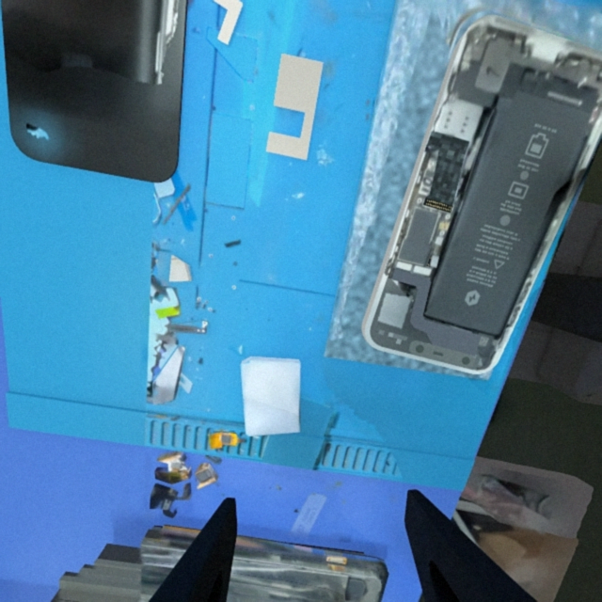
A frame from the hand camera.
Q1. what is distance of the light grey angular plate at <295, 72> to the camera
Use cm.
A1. Around 11 cm.

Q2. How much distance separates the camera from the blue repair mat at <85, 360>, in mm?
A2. Around 138 mm.

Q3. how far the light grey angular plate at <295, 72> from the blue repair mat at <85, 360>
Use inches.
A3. Around 7 in.

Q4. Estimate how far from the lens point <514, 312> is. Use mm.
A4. Around 121 mm.

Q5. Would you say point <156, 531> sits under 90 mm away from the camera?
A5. Nope.

